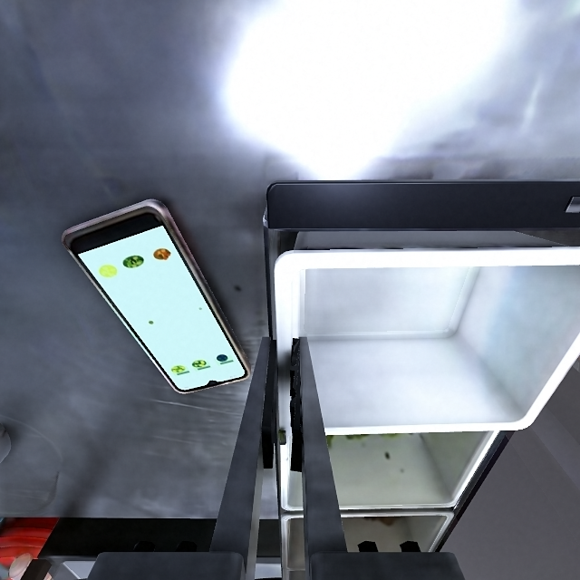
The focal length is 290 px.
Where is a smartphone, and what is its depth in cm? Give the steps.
Position in the image: (175, 318)
Edge pixels: (108, 213), (202, 389)
Apparent span = √((202 − 108)² + (389 − 213)²) = 200 px
Actual span ≈ 16.3 cm
Distance from the camera = focal length × actual span / apparent span = 290 × 16.3 / 200 = 23.6 cm
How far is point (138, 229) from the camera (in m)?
0.19
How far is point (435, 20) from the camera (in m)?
0.15
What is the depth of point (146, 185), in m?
0.19
